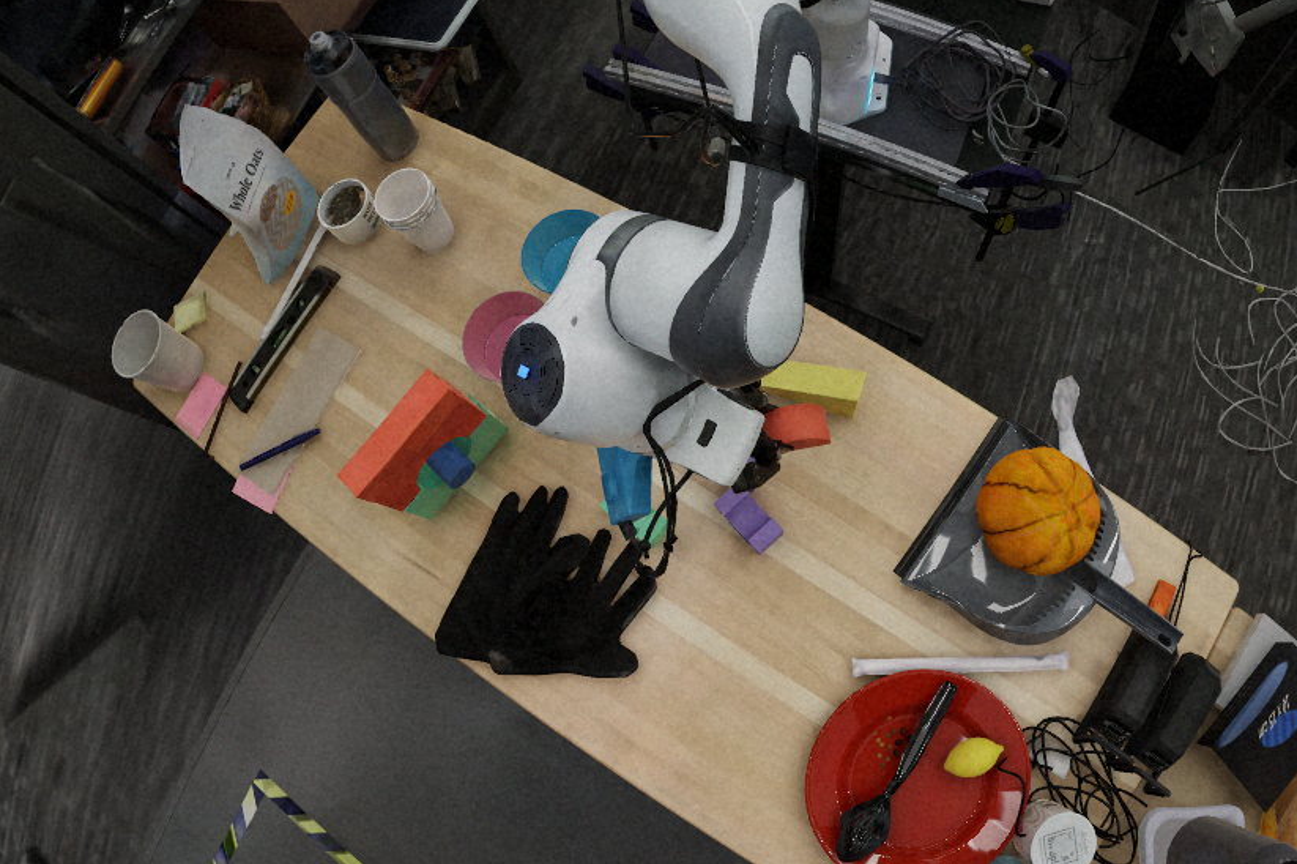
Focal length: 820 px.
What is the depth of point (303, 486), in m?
1.030
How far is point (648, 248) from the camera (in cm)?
52.9
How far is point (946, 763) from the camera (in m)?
0.846
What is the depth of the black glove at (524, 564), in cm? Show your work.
True span ≈ 23.2 cm
Edge pixels: (476, 660), (564, 487)
Apparent span = sqrt((564 - 476)^2 + (660 - 487)^2) = 194 px
Distance = focal length * true span / apparent span = 820 * 23.2 / 194 = 98.1 cm
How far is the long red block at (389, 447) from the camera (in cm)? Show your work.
True span ≈ 15.2 cm
Edge pixels: (351, 493), (445, 382)
Apparent span = sqrt((445 - 351)^2 + (493 - 382)^2) = 145 px
Distance = focal length * true span / apparent span = 820 * 15.2 / 145 = 86.0 cm
